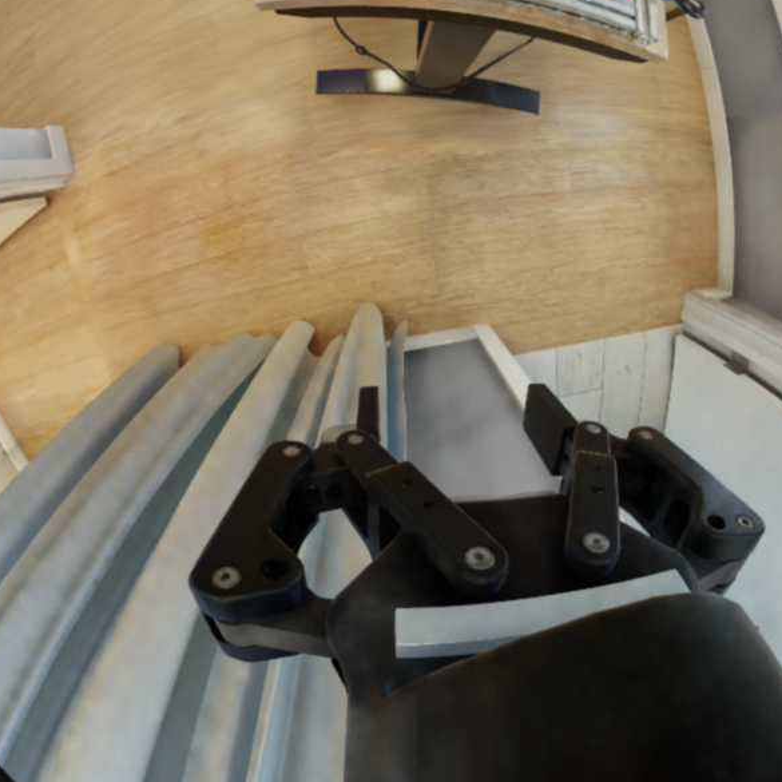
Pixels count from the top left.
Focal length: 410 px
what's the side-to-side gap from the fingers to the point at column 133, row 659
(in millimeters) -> 283mm to the left
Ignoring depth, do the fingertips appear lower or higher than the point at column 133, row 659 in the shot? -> higher
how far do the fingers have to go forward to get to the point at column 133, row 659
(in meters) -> 0.013m
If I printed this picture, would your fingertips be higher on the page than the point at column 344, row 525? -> yes
